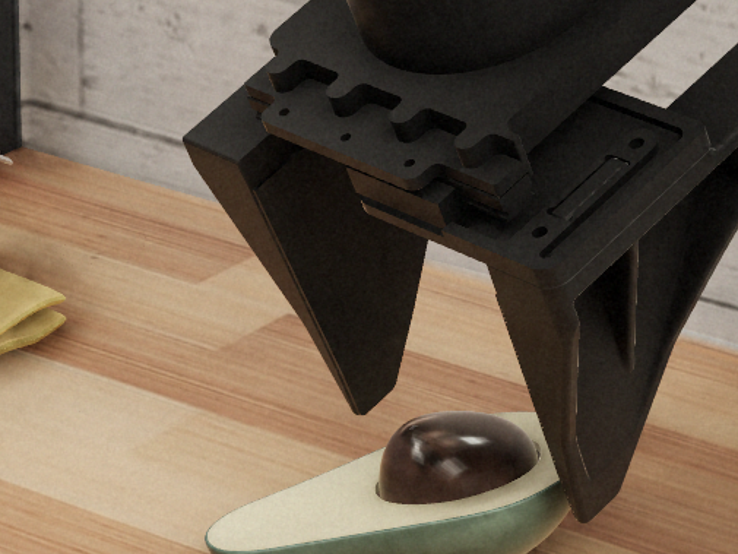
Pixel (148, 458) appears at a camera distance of 913 millimetres.
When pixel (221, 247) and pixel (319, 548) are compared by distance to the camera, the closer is pixel (319, 548).
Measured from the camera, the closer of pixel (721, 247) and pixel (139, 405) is pixel (721, 247).
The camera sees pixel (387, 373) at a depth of 887 millimetres.
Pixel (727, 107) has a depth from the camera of 801 millimetres.
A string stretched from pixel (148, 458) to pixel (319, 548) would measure 95 millimetres.
